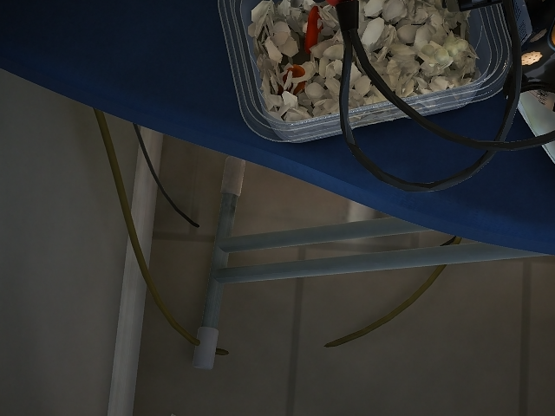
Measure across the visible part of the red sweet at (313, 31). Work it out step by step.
Physical size ≈ 2.9 cm
Opposite edges: (312, 46), (316, 6)
Apparent size = √((316 - 312)² + (46 - 6)²) = 40 px
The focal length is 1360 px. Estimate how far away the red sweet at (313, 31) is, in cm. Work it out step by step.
Distance = focal length × physical size / apparent size = 1360 × 2.9 / 40 = 98.6 cm
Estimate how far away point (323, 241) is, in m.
1.748
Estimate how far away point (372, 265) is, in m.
1.668
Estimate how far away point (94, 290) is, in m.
1.648
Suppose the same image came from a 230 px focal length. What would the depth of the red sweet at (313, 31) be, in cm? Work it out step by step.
Distance = focal length × physical size / apparent size = 230 × 2.9 / 40 = 16.7 cm
